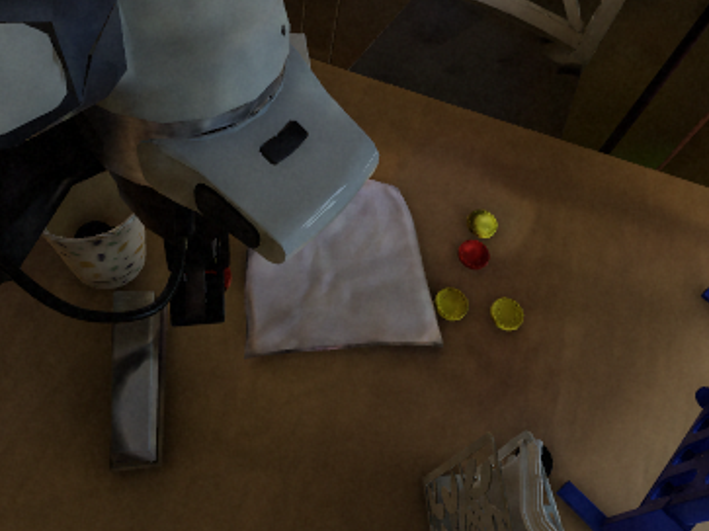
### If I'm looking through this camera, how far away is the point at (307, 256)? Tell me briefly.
Somewhere near 23.1 in.

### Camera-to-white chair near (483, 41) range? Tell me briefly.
I'd say 43.8 in.

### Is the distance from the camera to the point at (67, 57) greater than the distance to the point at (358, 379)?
No

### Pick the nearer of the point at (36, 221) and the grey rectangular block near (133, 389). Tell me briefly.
The point at (36, 221) is closer to the camera.

